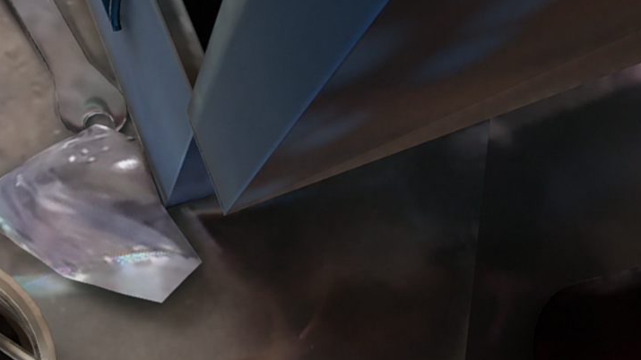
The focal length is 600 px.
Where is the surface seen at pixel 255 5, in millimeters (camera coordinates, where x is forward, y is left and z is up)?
(147, 16, 42)

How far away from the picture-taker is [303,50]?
0.13 meters

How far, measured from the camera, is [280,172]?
0.635 ft

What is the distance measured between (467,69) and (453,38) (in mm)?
33

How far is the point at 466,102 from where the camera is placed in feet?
0.68

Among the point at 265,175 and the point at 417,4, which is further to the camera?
the point at 265,175

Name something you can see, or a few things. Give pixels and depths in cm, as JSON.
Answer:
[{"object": "flat spanner", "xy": [42, 11], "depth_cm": 40.3}, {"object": "small purple bag", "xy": [85, 217], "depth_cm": 34.9}, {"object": "rod", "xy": [16, 353], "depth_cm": 24.3}]

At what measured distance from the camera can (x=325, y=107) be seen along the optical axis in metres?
0.14

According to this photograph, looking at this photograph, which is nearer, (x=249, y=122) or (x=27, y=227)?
(x=249, y=122)

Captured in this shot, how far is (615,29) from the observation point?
19.0 centimetres

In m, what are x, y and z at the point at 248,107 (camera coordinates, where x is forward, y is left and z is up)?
(0.171, 0.020, 0.020)

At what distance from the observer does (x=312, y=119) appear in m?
0.15

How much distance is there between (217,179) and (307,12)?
4.26 inches

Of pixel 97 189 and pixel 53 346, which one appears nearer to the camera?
pixel 53 346

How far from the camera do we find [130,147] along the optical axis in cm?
38.8

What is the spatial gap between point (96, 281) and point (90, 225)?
34 mm

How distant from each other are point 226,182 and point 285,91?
7.4 centimetres

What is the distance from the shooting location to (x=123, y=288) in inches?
14.09
